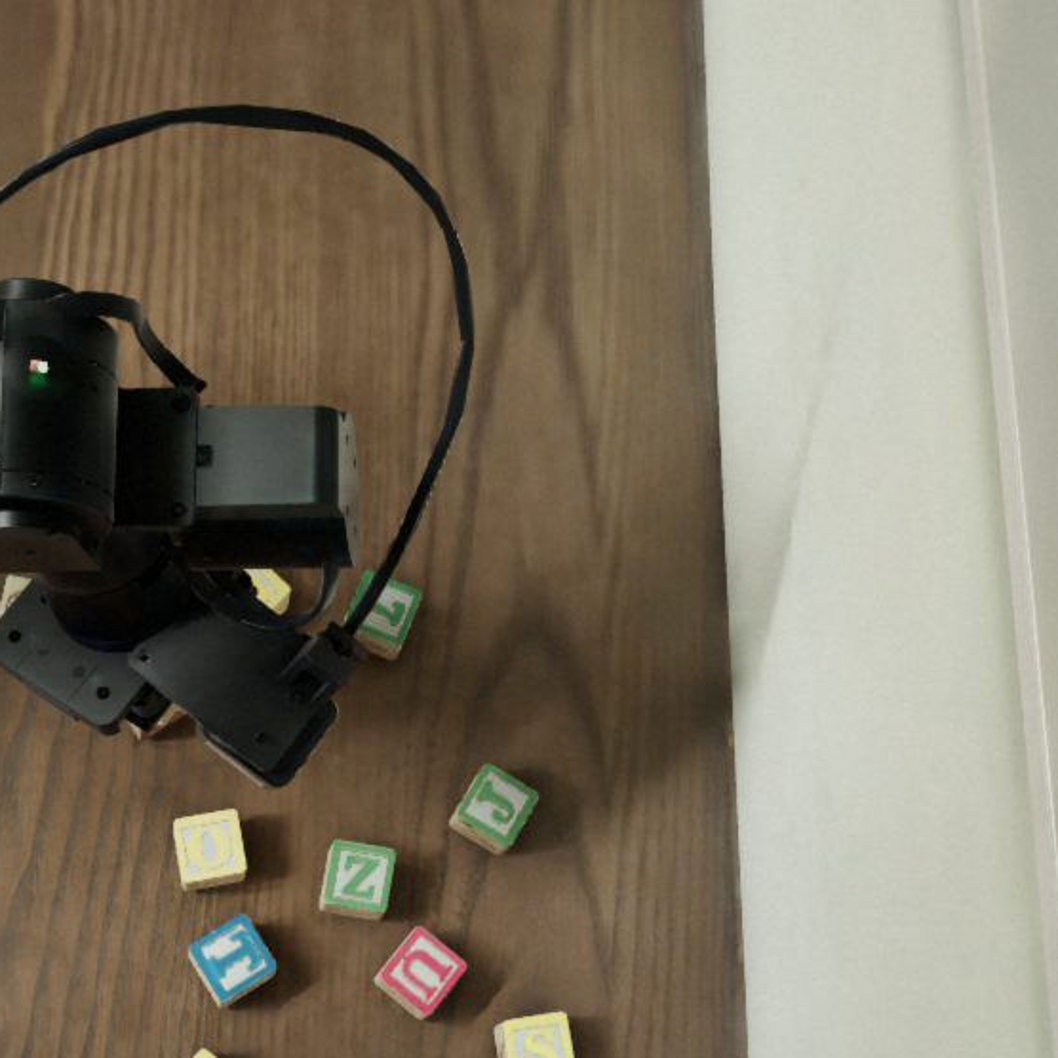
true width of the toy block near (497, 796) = 3.0 cm.
